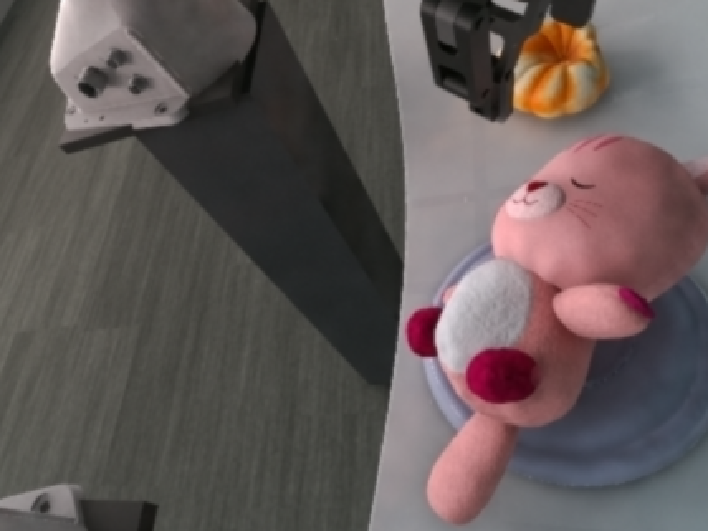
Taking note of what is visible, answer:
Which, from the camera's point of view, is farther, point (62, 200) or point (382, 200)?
point (62, 200)

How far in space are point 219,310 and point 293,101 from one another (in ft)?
3.060

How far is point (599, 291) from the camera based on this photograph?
281 mm

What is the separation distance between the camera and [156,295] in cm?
152.7

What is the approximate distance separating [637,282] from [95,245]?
174.8 centimetres

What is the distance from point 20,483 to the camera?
53.26 inches

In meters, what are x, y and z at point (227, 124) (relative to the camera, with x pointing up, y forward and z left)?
(0.137, 0.522, 0.124)

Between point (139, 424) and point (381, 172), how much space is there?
2.947 feet

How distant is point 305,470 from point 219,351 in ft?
1.270

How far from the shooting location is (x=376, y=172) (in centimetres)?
148.2

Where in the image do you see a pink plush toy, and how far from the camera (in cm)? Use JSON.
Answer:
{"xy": [533, 334], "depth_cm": 30.5}

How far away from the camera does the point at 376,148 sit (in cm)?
152.8

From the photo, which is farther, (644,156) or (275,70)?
(275,70)

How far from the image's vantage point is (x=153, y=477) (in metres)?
1.240

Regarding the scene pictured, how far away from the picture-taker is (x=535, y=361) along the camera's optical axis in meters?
0.299

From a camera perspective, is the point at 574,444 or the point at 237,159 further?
the point at 237,159

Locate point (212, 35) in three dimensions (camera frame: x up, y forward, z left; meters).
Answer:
(0.205, 0.474, 0.126)

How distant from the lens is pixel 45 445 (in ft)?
4.553
